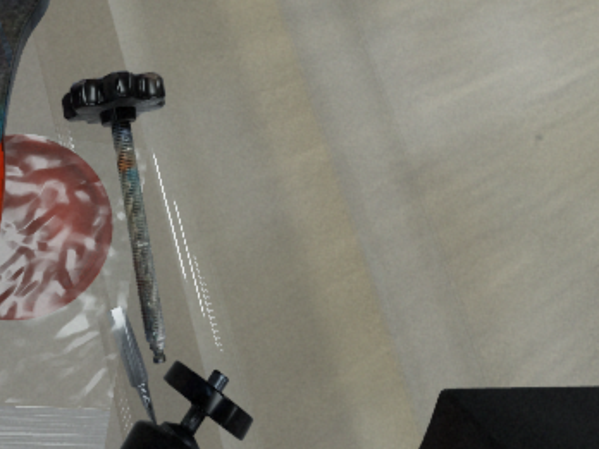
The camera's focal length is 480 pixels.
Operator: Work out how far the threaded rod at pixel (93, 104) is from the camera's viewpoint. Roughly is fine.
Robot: Around 14cm
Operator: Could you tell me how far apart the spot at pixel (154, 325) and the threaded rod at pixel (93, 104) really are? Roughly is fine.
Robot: Around 8cm
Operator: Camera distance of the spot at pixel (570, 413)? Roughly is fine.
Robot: Around 6cm
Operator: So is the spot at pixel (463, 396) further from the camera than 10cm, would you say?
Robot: No
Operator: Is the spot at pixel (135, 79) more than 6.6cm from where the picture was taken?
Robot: Yes
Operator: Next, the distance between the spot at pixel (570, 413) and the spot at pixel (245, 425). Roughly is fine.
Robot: Around 11cm
